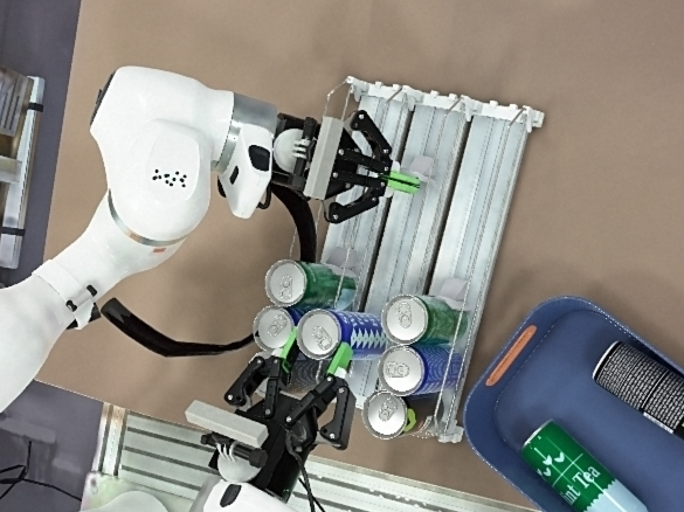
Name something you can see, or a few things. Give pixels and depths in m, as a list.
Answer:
- green beverage can [396, 319]: 1.004 m
- blue beverage can [419, 369]: 0.990 m
- black can [644, 385]: 0.967 m
- white beverage can dispenser [402, 243]: 1.153 m

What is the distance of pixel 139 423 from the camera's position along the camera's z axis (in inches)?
58.03

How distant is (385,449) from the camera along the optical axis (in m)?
1.150

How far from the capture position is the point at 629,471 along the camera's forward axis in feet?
3.338

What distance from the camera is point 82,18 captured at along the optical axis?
1.411 m

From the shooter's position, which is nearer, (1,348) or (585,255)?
(1,348)

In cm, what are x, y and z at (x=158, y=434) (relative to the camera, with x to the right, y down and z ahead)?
(-27.8, 27.0, 145.8)

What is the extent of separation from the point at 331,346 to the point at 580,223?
1.023 ft

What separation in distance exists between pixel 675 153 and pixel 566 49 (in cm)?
17.1

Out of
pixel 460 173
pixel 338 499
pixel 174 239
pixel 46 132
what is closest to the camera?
pixel 174 239

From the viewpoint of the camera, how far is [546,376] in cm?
106.3

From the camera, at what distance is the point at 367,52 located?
47.37 inches

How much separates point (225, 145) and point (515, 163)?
336 mm

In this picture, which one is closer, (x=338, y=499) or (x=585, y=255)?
(x=585, y=255)

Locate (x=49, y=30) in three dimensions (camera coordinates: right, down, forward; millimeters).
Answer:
(-798, -614, 2639)

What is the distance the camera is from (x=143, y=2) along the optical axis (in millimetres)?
1364

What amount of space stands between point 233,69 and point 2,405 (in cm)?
60.3

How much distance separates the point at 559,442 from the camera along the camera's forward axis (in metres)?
1.006
